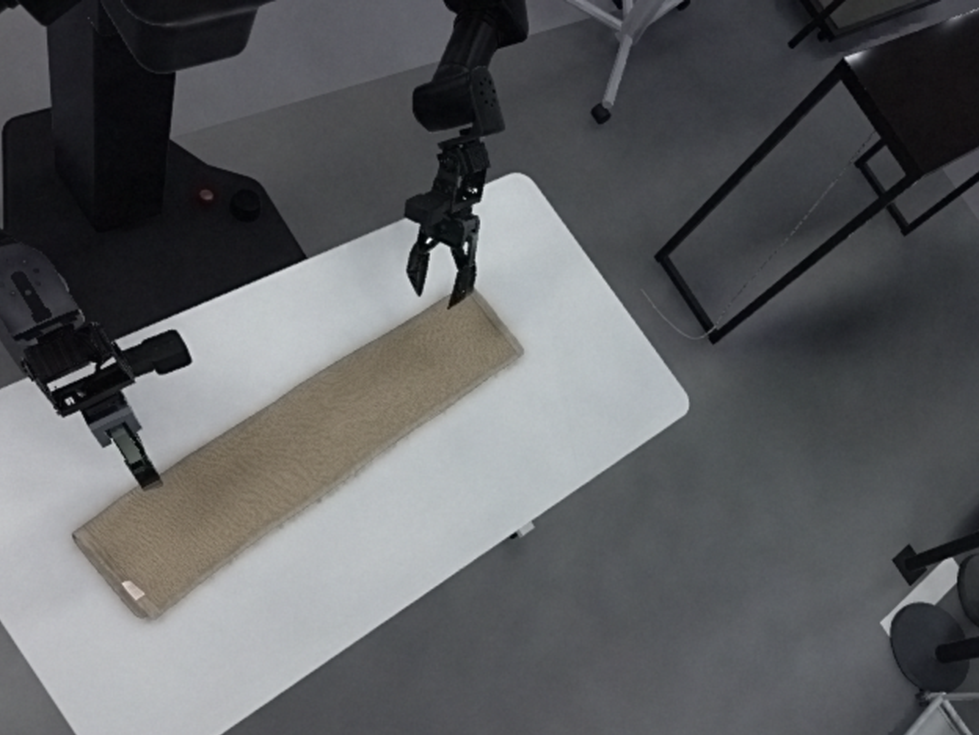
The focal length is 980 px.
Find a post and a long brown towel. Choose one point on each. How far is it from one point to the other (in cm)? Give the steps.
Post: at (920, 646), depth ≈ 298.2 cm
Long brown towel: at (438, 369), depth ≈ 172.4 cm
Difference in the image plane ≈ 147.3 cm
Depth difference = 298.2 - 172.4 = 125.8 cm
Total distance = sqrt(difference in the image plane^2 + depth difference^2) = sqrt(147.3^2 + 125.8^2) = 193.7 cm
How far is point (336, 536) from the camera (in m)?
1.555
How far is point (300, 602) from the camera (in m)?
1.496
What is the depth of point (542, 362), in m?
1.834
